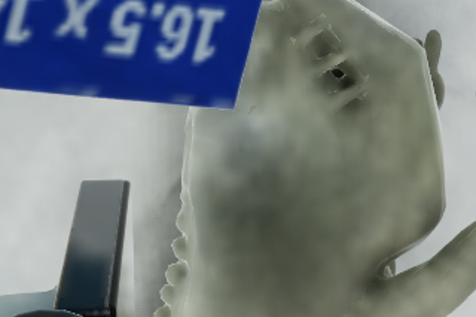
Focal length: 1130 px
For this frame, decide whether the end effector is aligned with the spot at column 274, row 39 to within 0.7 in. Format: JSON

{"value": false}

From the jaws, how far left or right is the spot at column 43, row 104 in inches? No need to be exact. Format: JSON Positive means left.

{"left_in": 2}

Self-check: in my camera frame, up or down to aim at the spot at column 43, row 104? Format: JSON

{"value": "up"}

